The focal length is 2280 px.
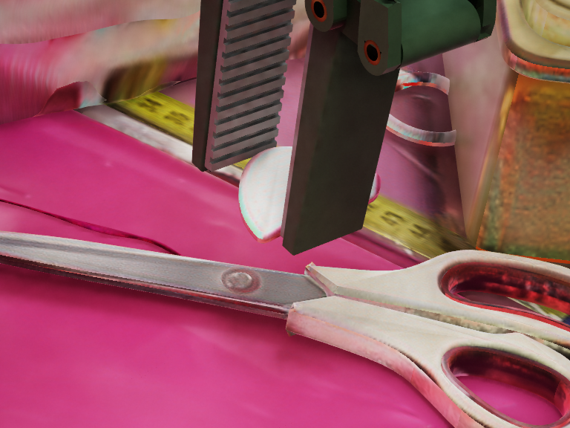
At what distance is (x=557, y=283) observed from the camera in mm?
679

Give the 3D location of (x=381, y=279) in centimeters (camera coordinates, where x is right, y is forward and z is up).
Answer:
(2.8, 66.7, -1.9)

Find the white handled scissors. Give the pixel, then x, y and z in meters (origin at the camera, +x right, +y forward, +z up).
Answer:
(365, 316), at (0.023, 0.652, -0.029)

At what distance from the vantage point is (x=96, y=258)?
0.66 m

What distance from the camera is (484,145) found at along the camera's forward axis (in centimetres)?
69.4

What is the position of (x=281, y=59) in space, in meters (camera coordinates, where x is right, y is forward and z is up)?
(-0.001, 0.597, 0.040)

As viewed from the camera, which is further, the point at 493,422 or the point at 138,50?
the point at 138,50

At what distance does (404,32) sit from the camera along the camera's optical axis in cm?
52.0

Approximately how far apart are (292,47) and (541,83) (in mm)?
130

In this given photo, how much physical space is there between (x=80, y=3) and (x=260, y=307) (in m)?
0.11

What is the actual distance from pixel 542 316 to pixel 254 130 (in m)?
0.11

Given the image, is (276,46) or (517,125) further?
(517,125)

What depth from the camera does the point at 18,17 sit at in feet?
2.26

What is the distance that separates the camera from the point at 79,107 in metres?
0.73

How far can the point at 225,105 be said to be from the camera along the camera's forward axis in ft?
1.95

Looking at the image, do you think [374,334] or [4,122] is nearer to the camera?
[374,334]

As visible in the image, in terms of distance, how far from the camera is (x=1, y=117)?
718mm

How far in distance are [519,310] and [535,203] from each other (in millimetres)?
41
